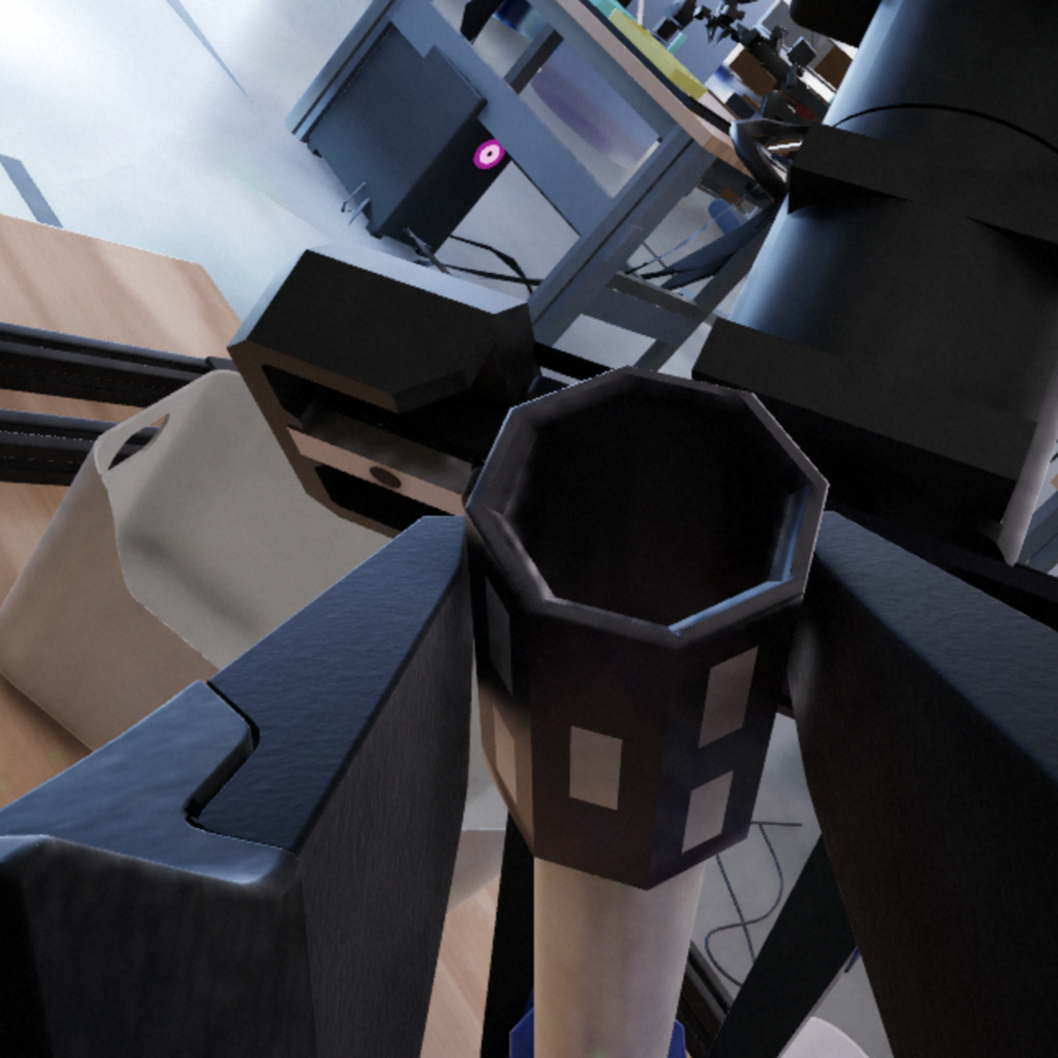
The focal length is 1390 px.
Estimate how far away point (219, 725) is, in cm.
6.7
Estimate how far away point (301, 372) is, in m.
0.211
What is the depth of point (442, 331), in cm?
20.8
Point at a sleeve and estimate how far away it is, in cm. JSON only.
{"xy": [616, 707], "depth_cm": 8.8}
